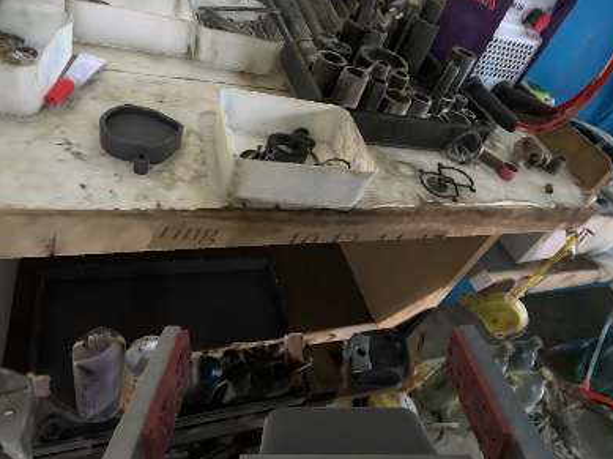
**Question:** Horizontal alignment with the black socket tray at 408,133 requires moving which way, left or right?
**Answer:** right

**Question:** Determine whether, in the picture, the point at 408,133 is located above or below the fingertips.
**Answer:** Above.

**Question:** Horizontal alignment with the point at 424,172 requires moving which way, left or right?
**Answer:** right

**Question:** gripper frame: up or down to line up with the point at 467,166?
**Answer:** down

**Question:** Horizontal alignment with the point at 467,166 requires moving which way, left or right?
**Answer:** right

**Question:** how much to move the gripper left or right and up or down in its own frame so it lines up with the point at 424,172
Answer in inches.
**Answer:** right by 4.5; down by 1.4

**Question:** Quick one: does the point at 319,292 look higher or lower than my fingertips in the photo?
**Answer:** Higher.

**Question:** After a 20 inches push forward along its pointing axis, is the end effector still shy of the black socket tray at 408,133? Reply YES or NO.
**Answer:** NO.

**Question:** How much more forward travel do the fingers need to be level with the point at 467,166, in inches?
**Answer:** 12.8

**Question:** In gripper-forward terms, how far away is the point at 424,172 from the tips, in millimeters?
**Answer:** 280

